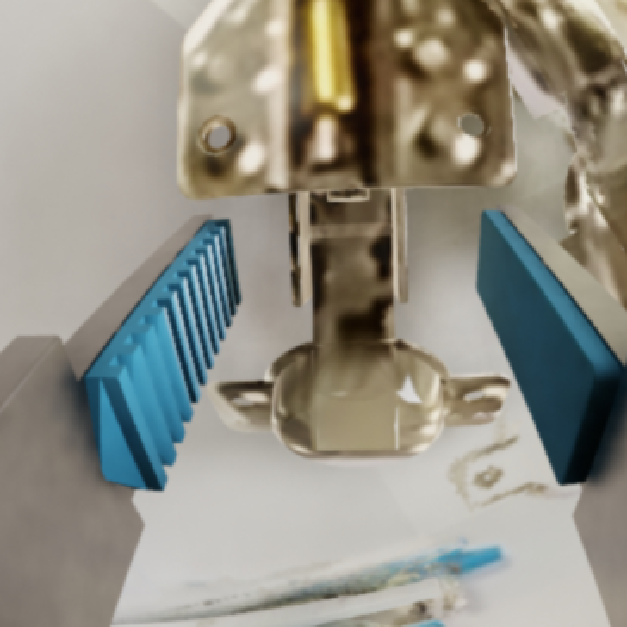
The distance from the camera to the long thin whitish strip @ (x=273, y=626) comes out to 0.123 metres.
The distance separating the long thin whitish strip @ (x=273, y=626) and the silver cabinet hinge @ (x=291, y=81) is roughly 0.137 metres.
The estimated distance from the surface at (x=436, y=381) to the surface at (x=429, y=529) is 0.053 metres.
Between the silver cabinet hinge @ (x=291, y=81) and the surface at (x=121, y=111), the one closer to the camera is the silver cabinet hinge @ (x=291, y=81).
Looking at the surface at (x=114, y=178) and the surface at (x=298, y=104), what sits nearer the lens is the surface at (x=298, y=104).
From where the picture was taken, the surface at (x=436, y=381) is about 0.090 metres away.
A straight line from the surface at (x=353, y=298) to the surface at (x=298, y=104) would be 0.035 metres long.
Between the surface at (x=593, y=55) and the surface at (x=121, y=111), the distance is 0.098 metres.
